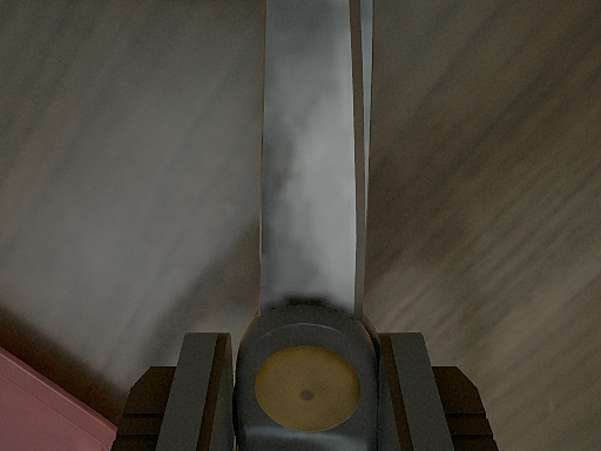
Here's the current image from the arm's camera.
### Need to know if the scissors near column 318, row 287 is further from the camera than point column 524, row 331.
no

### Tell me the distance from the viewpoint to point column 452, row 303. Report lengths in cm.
about 17.4 cm

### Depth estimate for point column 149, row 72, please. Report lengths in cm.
about 14.7 cm

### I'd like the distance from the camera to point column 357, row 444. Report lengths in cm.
about 11.1 cm

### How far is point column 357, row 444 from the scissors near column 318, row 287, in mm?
about 27 mm

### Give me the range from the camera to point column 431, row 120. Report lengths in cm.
about 15.2 cm

